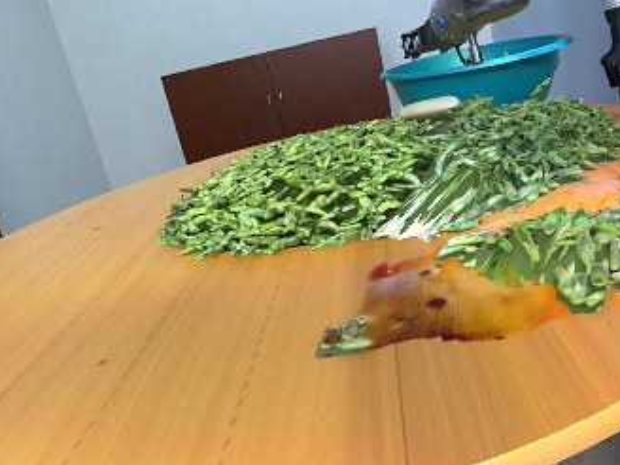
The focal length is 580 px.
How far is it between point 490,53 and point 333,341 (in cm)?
113.5

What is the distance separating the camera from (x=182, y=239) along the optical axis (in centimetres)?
88.0

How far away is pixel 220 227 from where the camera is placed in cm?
83.8

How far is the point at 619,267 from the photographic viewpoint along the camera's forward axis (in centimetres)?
50.8

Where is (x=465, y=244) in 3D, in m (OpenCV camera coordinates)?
(0.171, 0.013, 0.631)

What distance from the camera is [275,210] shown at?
80.1cm

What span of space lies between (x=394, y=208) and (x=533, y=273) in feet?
0.865

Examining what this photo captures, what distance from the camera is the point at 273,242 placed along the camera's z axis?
2.500 ft

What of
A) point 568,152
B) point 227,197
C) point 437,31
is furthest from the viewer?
point 227,197

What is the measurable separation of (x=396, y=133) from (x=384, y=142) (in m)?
0.069

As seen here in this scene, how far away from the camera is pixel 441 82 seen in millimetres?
1137

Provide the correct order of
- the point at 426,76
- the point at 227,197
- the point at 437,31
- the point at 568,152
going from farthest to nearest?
the point at 426,76
the point at 227,197
the point at 568,152
the point at 437,31

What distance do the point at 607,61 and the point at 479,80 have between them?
0.793ft

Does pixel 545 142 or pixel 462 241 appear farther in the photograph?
pixel 545 142

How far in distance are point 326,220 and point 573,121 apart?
40.9 cm

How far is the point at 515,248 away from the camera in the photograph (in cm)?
57.1

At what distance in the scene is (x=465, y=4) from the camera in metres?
0.490

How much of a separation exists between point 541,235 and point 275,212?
357mm

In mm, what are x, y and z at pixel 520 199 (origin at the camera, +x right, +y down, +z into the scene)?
(270, -43, 734)

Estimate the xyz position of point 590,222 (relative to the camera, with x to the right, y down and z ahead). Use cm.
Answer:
(27.5, -1.1, 56.0)

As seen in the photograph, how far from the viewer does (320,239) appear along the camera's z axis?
74.3 centimetres

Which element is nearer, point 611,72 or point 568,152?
point 568,152

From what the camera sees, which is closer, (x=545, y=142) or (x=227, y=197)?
(x=545, y=142)
